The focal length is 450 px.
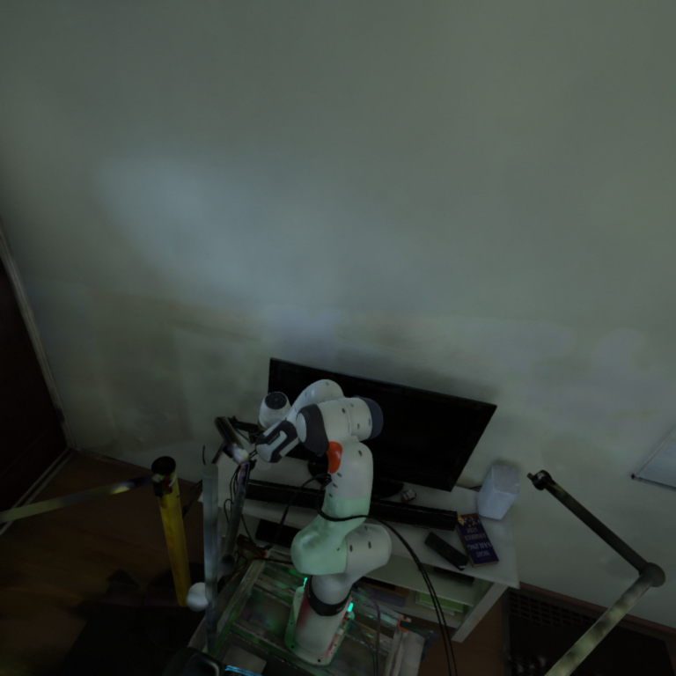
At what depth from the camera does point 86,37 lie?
1.230 meters

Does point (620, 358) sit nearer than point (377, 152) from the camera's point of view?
No

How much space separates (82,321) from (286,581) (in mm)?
1322

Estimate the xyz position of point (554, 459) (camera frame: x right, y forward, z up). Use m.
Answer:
(0.830, 1.728, -0.465)

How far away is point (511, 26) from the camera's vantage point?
1.009 meters

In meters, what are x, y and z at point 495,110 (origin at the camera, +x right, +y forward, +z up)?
(0.387, 1.110, 0.561)

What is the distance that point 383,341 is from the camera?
1591 millimetres

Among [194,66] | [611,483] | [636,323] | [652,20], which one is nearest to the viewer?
[652,20]

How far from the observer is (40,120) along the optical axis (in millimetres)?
1403

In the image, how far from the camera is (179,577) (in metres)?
1.733

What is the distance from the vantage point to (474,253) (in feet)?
4.363

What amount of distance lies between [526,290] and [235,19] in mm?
1078

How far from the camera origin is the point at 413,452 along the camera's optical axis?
1735 millimetres

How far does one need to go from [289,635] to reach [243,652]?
5.11 inches

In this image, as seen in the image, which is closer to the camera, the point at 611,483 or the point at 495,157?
the point at 495,157

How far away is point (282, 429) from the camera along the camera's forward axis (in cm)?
125.7

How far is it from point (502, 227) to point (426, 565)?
1.446 metres

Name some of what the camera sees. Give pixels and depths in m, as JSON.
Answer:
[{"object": "black speaker", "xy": [393, 508], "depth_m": 1.708}, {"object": "purple book", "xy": [474, 540], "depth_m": 1.705}, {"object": "black remote", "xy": [436, 540], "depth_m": 1.681}]
